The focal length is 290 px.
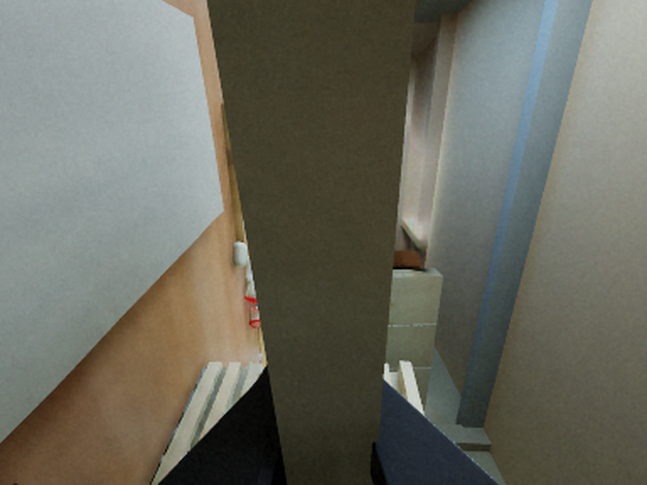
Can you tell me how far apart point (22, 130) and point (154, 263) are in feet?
0.50

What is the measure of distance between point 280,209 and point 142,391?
0.37 m

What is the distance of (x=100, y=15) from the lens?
0.22m

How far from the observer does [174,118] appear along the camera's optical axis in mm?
323

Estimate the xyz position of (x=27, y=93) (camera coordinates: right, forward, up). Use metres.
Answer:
(-0.173, 0.165, 0.087)

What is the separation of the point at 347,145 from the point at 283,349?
0.091 ft

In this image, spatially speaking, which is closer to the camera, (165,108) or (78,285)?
(78,285)

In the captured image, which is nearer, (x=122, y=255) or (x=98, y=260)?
(x=98, y=260)

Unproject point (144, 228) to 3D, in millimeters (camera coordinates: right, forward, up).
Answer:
(-172, 272, 14)

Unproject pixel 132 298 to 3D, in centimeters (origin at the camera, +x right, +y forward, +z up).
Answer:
(-17.3, 25.7, -5.1)

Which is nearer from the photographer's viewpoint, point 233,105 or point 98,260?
point 233,105

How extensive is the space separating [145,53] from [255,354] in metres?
0.69

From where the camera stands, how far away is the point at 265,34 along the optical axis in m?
0.02

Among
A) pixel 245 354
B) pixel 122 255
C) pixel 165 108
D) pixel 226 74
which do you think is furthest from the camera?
pixel 245 354

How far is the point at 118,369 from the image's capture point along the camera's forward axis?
0.27 metres

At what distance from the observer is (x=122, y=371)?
270 millimetres

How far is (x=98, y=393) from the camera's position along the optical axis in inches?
9.55

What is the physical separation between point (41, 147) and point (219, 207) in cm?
28.8

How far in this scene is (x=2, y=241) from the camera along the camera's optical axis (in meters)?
0.15

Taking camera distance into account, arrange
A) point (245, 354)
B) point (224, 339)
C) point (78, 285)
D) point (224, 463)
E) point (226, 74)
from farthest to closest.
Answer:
point (245, 354)
point (224, 339)
point (78, 285)
point (224, 463)
point (226, 74)

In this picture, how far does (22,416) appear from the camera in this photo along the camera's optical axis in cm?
16.5

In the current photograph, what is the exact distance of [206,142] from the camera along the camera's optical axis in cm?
40.7

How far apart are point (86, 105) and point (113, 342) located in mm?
200
